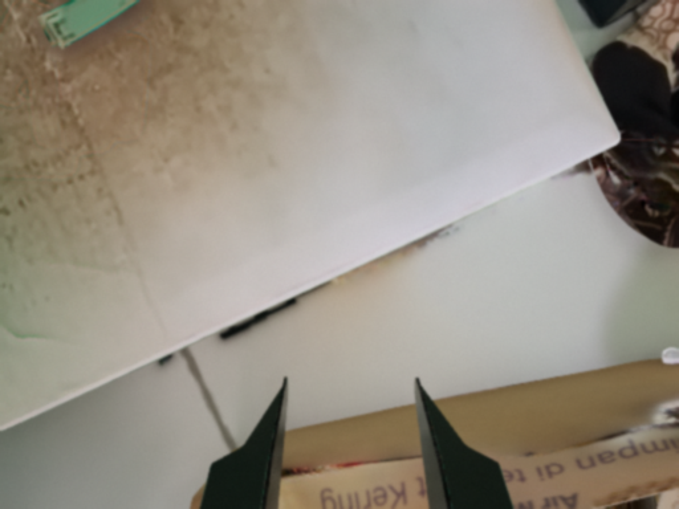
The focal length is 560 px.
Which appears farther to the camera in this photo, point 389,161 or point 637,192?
point 637,192

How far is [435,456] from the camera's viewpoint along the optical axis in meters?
0.112

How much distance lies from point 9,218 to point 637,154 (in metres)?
0.268

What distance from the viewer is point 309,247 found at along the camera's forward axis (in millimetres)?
178

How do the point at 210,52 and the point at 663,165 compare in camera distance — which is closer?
the point at 210,52

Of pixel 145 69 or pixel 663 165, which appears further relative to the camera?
pixel 663 165

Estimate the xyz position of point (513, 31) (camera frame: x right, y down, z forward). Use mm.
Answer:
(57, -73, 181)

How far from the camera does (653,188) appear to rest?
10.45 inches

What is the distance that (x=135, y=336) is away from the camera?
0.578 feet

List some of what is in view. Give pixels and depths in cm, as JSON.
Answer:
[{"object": "flat green strip", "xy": [65, 31], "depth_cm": 17.9}]

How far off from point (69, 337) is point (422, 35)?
0.149 m

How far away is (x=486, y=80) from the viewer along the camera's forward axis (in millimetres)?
181

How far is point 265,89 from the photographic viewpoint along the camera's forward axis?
181 millimetres

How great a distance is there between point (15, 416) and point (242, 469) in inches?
4.24

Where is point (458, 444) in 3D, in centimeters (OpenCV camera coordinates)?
(2.4, 3.9, 11.3)

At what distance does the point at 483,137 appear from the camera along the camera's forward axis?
180 millimetres

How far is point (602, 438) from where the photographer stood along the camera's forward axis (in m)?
0.188

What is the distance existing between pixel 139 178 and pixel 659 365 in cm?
25.1
